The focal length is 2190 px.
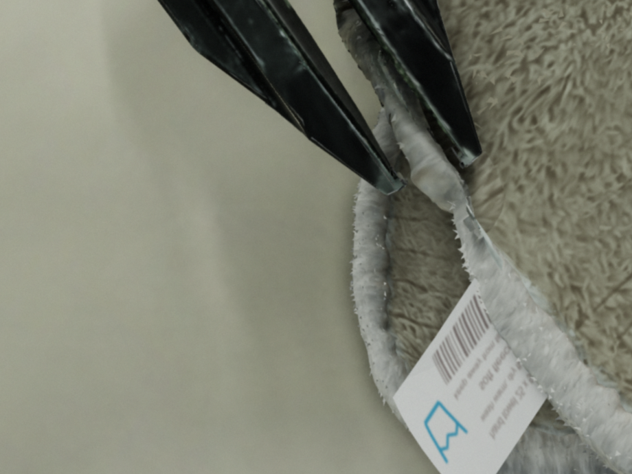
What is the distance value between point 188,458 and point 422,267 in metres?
0.057

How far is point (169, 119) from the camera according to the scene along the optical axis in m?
0.439

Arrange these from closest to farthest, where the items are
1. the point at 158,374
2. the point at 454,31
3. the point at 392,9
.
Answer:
the point at 392,9
the point at 454,31
the point at 158,374

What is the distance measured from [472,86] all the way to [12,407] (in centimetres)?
10.8

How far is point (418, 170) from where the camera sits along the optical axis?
0.366 metres

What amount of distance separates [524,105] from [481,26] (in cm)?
1.7

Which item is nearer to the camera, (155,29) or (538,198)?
(538,198)

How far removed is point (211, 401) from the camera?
1.349 ft

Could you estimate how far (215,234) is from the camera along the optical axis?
0.427 meters

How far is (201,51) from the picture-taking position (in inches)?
14.20

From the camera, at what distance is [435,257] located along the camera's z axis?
41.5 cm

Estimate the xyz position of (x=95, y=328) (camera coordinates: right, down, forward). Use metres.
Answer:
(-0.042, 0.017, 0.420)

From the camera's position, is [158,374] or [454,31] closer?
[454,31]

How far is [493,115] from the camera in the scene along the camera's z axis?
379mm

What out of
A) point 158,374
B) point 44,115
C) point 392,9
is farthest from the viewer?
point 44,115

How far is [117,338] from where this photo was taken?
16.48 inches

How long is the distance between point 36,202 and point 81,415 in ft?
0.154

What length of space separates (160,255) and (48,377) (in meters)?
0.032

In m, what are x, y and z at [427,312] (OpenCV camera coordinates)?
(0.021, 0.014, 0.410)

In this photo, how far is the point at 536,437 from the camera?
39.6cm

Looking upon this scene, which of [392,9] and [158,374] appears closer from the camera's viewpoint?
[392,9]

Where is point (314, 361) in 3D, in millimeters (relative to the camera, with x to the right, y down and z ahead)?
(0, 24, 413)

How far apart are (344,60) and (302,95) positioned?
0.086 metres
